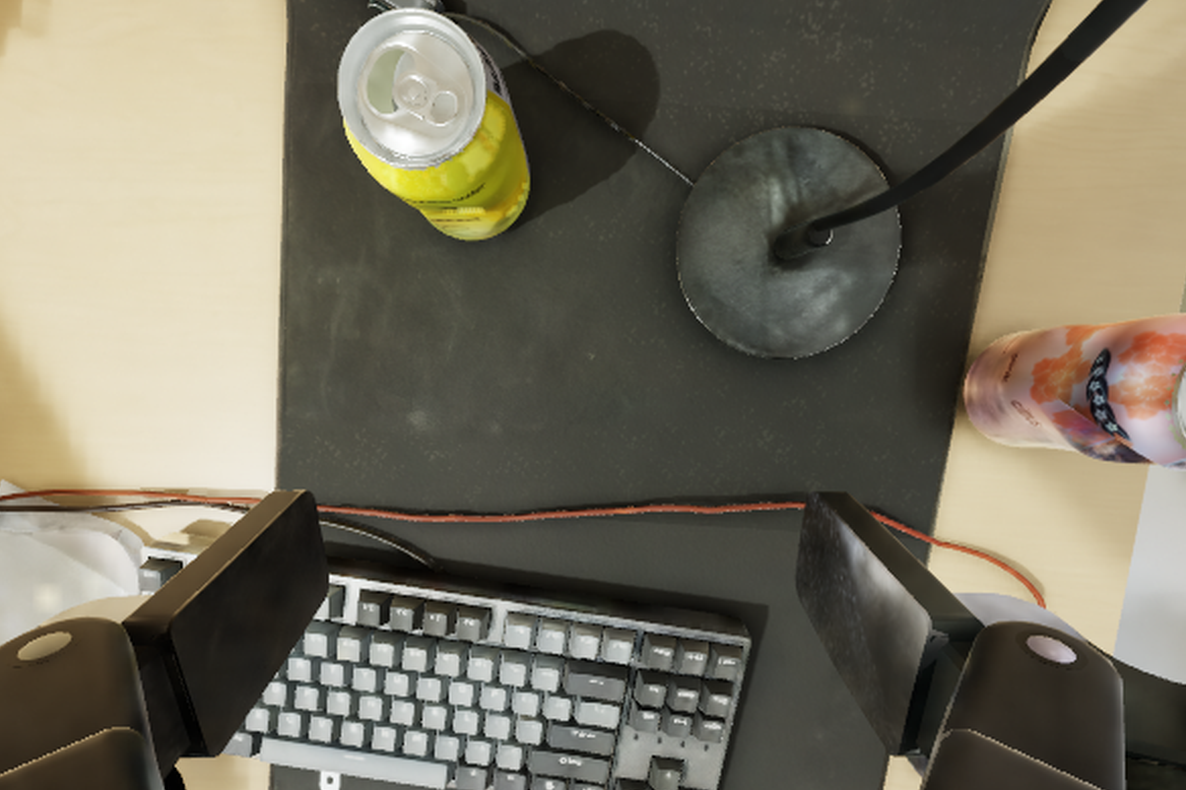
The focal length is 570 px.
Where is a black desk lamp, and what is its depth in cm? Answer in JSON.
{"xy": [754, 265], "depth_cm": 30.7}
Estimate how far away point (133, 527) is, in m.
0.357
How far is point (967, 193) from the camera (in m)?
0.320
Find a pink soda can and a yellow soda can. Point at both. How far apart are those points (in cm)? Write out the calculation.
Pink soda can: at (1166, 370), depth ≈ 22.4 cm
Yellow soda can: at (415, 118), depth ≈ 20.9 cm
Offset across the image ≈ 30.4 cm
Depth offset = 22.4 - 20.9 = 1.5 cm
Distance = √(offset across the image² + depth offset²) = √(30.4² + 1.5²) = 30.4 cm
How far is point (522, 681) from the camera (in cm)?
32.7
